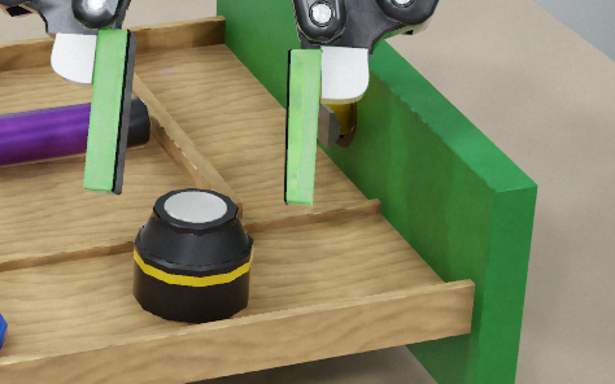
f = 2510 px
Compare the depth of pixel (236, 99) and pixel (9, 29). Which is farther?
pixel (9, 29)

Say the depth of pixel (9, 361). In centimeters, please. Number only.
56.4

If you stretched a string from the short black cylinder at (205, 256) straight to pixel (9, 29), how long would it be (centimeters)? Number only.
27.8

